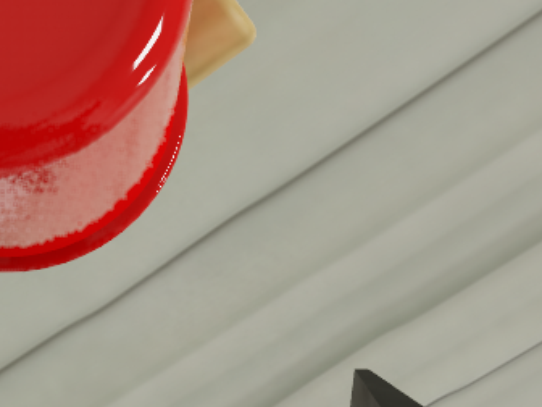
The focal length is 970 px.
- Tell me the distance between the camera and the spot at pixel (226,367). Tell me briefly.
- 55.4 cm, roughly.
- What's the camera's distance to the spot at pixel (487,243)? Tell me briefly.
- It's 56.4 cm away.
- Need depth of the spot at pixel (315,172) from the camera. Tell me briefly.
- That's 48.0 cm.
